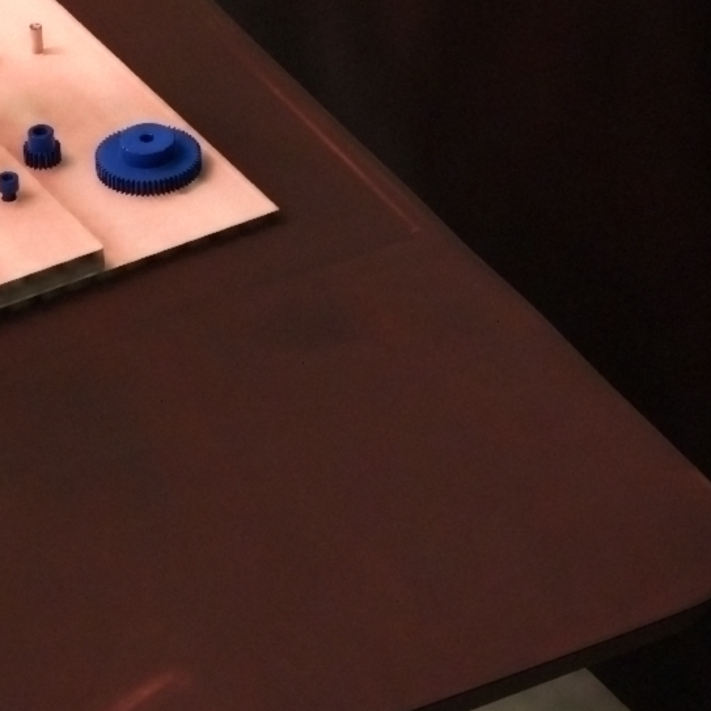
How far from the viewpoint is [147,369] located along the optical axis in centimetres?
251.5

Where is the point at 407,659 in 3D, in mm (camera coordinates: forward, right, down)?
(2307, 26, 153)

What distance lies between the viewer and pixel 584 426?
8.079 ft

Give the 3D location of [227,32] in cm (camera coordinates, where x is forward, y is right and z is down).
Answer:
(280.0, -7.9, -19.9)

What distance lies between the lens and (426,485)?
2.424 meters

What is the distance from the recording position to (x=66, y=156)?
2.680 metres

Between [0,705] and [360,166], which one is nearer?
[0,705]

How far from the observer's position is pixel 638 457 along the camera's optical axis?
2.439 m

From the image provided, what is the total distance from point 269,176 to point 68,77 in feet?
0.524

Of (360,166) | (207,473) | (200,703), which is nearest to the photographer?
(200,703)

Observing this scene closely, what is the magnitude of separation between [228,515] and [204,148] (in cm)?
34.5

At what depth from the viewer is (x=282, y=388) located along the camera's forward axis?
249.8cm

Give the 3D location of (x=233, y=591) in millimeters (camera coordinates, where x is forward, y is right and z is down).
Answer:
(2355, -63, 122)

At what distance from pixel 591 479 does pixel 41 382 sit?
31.4 centimetres

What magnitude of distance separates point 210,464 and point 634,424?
230 millimetres

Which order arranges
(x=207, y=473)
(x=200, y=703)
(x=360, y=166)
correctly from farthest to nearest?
(x=360, y=166) → (x=207, y=473) → (x=200, y=703)

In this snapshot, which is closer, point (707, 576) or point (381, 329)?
point (707, 576)

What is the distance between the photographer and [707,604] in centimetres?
237.1

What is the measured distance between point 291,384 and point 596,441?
17.4 cm

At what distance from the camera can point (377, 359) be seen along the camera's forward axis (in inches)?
99.11

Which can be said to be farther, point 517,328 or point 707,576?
point 517,328

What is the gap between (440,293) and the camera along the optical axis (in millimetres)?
2567

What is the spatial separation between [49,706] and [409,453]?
274mm
